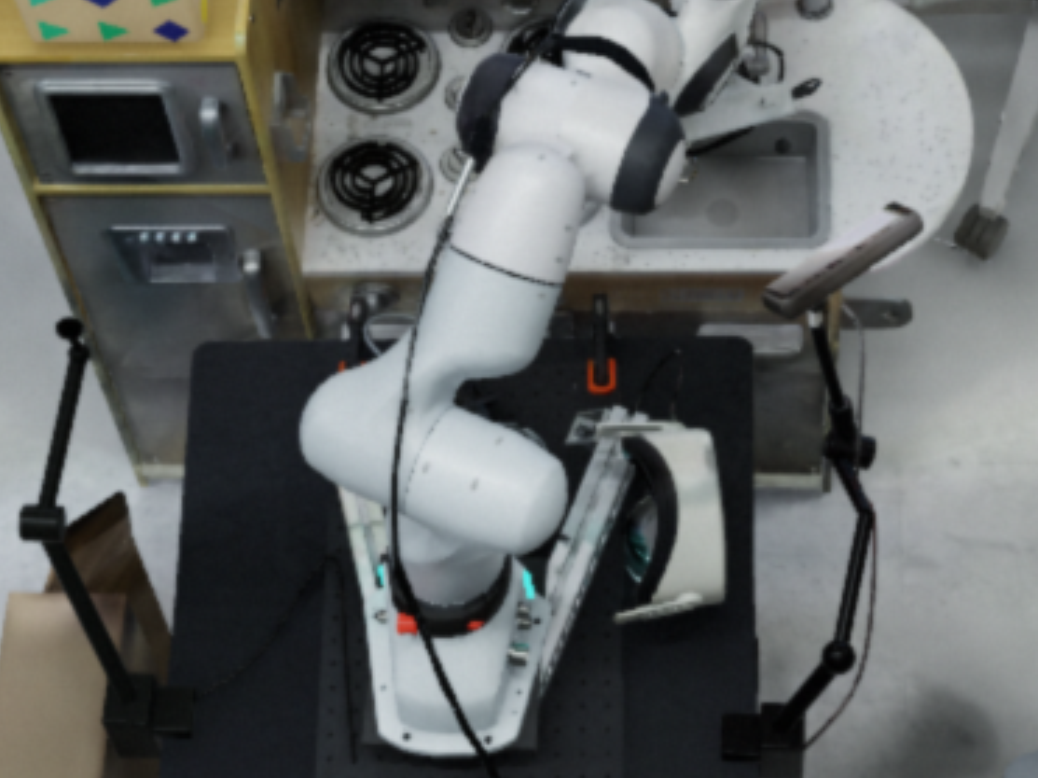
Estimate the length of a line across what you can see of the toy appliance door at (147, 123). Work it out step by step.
True span: about 24.9 cm
Endpoints: (17, 123), (251, 123)
Span in the image = 251 - 17 = 234 px
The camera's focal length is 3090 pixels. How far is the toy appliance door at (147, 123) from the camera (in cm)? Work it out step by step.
Distance from the camera = focal length * true span / span in the image = 3090 * 24.9 / 234 = 328.8 cm
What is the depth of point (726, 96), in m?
3.325
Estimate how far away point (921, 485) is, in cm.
399.8
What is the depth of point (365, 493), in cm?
279.3
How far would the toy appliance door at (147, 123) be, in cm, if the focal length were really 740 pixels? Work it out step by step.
Distance from the camera = focal length * true span / span in the image = 740 * 24.9 / 234 = 78.7 cm
